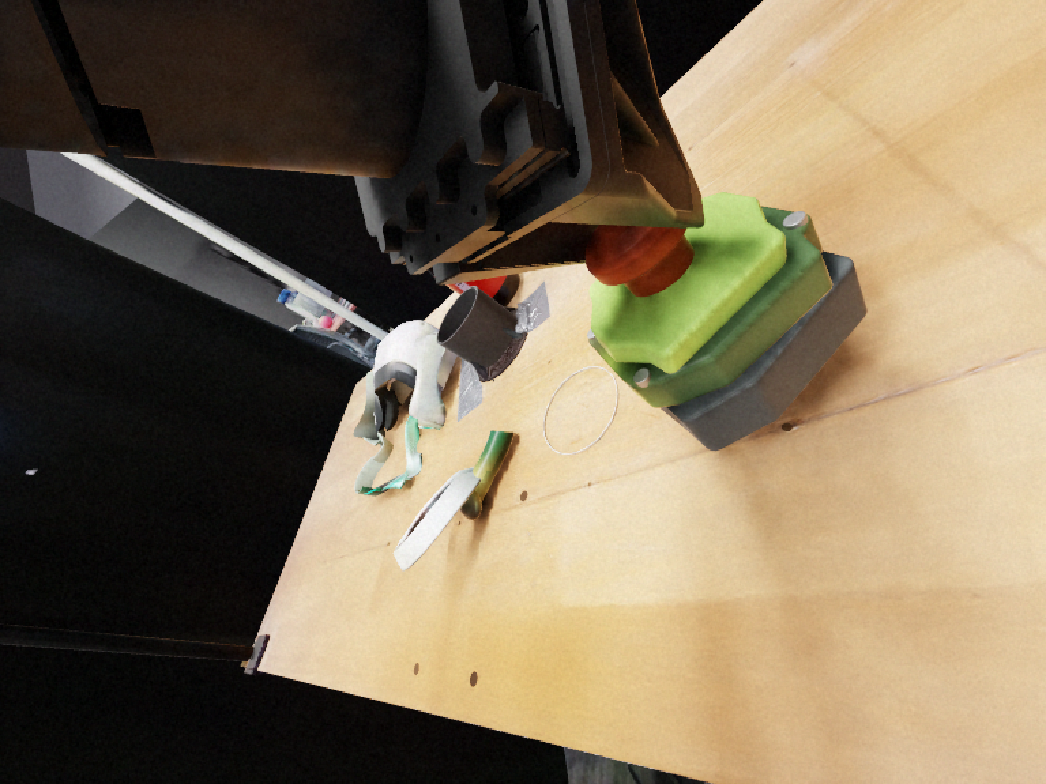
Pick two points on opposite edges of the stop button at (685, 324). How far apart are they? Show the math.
Actual size ≈ 8.9 cm
Opposite edges: (631, 389), (783, 209)
Size in the image = √((783 − 631)² + (389 − 209)²) = 236 px
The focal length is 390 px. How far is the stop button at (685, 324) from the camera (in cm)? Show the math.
Distance from the camera = focal length × actual size ÷ size in the image = 390 × 8.9 ÷ 236 = 14.7 cm
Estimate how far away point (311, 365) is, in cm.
102.7
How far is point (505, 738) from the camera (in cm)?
96.5
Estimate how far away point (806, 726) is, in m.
0.147
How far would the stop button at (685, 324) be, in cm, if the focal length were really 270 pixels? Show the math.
Distance from the camera = focal length × actual size ÷ size in the image = 270 × 8.9 ÷ 236 = 10.2 cm
